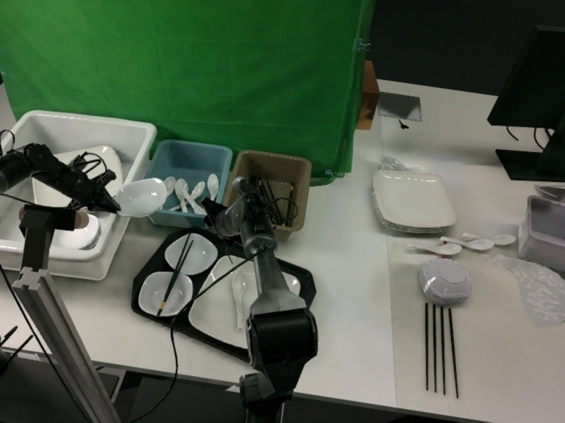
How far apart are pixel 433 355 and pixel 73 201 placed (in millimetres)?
922

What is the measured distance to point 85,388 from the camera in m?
0.749

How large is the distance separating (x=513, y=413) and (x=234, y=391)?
0.630 metres

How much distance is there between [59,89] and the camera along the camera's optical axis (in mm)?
1362

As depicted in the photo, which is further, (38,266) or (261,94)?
(261,94)

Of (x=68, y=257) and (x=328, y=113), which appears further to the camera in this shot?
(x=328, y=113)

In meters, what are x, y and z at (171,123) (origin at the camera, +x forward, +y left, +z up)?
(1.420, 0.341, 0.271)

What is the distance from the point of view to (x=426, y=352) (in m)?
1.125

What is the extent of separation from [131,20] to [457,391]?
1.208m

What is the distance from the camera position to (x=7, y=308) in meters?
1.112

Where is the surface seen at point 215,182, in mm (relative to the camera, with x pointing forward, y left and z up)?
(1439, 209, 90)

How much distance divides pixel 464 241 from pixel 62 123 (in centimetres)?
125.4

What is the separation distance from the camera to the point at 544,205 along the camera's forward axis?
4.526 ft

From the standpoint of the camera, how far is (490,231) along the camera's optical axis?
1428 mm

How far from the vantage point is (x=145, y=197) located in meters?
1.163

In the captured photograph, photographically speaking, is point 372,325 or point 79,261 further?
point 372,325

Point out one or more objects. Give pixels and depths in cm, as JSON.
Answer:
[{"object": "white dish", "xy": [440, 270], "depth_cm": 122.1}, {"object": "white plate", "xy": [401, 190], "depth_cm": 147.2}]

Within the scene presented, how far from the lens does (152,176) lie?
1.344 metres
